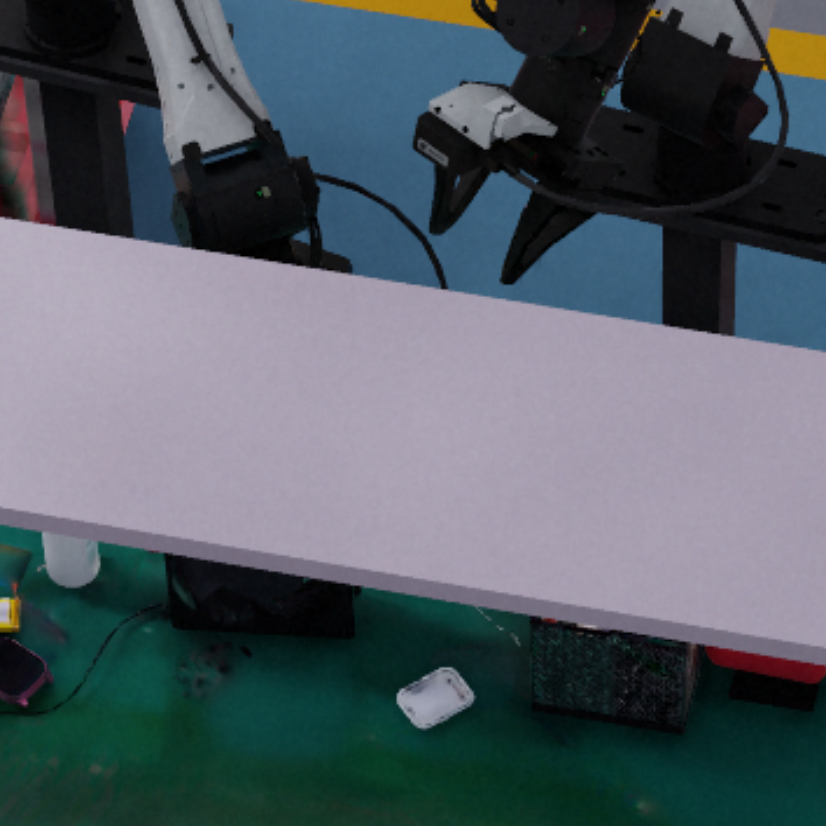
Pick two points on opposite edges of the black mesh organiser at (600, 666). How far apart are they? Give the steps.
Actual size ≈ 10.9 cm
Opposite edges: (529, 662), (694, 690)
Size in pixels = √((694 − 529)² + (690 − 662)²) = 167 px
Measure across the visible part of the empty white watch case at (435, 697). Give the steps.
Actual size ≈ 4.4 cm
Opposite edges: (406, 713), (464, 682)
Size in pixels = √((464 − 406)² + (713 − 682)²) = 66 px
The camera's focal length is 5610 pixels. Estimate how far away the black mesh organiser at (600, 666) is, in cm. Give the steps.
Distance from the camera = focal length × actual size / size in pixels = 5610 × 10.9 / 167 = 366.2 cm
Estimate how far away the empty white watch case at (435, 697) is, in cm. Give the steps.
Distance from the camera = focal length × actual size / size in pixels = 5610 × 4.4 / 66 = 374.0 cm
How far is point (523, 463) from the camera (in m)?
3.188
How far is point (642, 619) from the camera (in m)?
3.121
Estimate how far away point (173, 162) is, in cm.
352.3
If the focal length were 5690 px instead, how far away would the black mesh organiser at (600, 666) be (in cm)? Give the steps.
Distance from the camera = focal length × actual size / size in pixels = 5690 × 10.9 / 167 = 371.4 cm
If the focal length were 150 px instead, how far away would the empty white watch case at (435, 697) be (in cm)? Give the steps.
Distance from the camera = focal length × actual size / size in pixels = 150 × 4.4 / 66 = 10.0 cm
